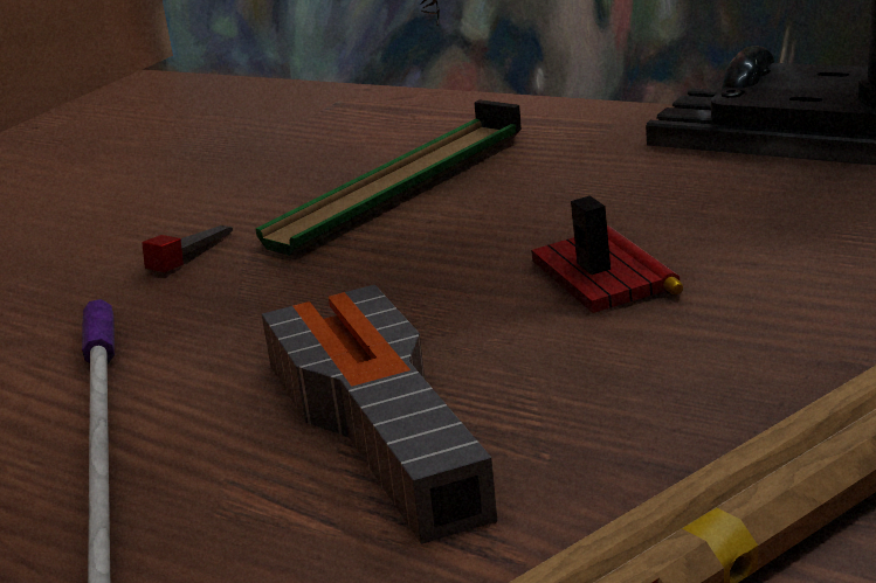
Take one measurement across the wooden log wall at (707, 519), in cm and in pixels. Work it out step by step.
Real size ≈ 3.4 cm
Opposite edges: (683, 479), (742, 579)
Size in pixels = √((742 - 683)² + (579 - 479)²) = 116 px
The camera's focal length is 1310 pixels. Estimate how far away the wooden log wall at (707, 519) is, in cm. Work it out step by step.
Distance = focal length × real size / size in pixels = 1310 × 3.4 / 116 = 38.4 cm
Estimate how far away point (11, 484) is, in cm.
47.9
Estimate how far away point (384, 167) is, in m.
0.686
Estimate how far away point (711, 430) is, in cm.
44.0
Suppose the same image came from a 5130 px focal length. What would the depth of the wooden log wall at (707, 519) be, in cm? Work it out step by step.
Distance = focal length × real size / size in pixels = 5130 × 3.4 / 116 = 150.4 cm
